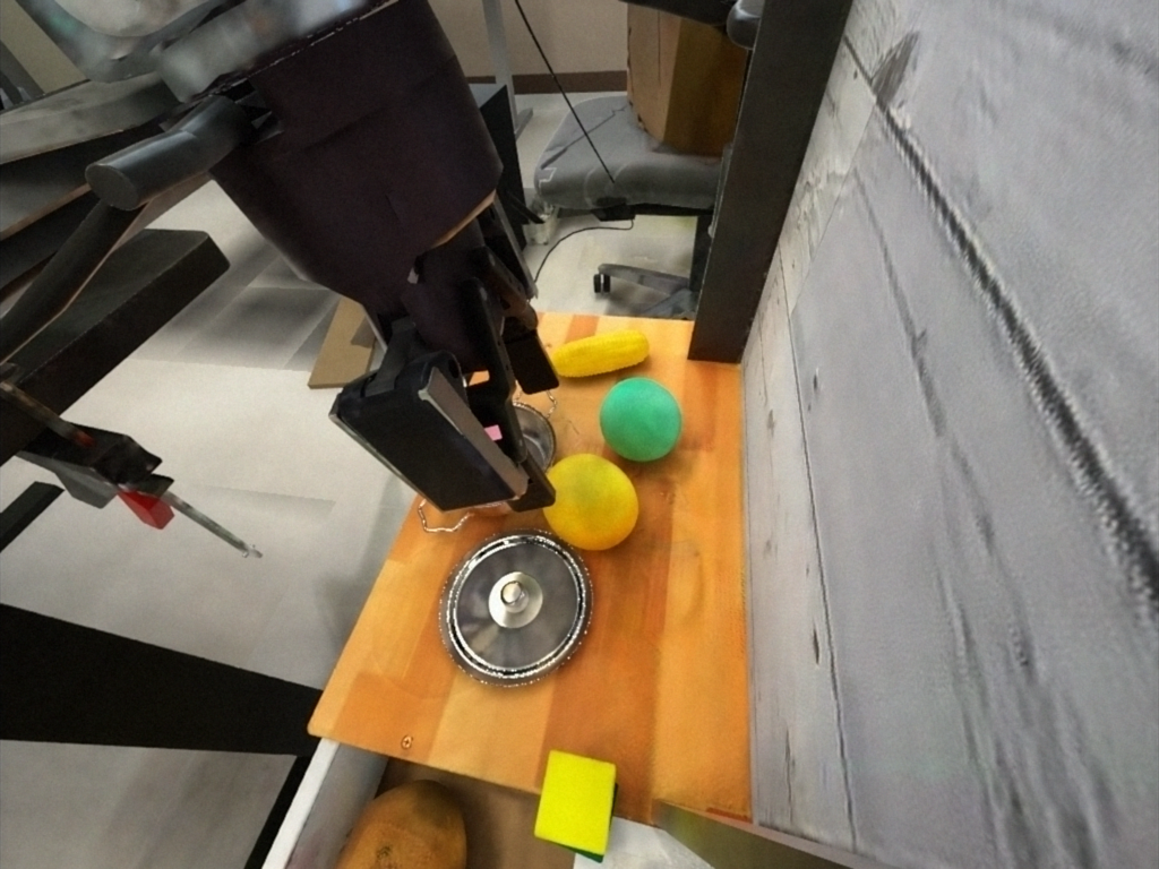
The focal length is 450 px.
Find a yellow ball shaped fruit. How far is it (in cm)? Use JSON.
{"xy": [583, 482], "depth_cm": 27.7}
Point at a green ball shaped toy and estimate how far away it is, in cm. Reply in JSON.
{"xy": [634, 427], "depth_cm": 31.6}
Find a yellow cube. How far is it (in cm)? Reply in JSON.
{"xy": [586, 782], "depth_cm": 18.9}
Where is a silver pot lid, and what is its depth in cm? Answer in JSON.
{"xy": [520, 582], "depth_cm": 29.9}
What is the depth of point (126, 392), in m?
1.327
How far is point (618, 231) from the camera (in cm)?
169.9
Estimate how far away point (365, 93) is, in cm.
10.0
